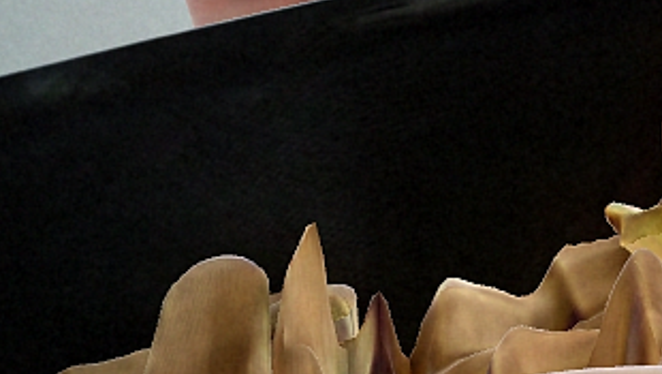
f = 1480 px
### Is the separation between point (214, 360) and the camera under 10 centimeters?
no

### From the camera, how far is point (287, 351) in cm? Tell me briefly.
The depth is 22.1 centimeters.

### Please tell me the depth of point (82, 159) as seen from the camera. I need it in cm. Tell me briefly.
Roughly 27.9 centimeters.

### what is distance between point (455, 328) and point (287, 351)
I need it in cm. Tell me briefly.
About 2.8 centimeters.

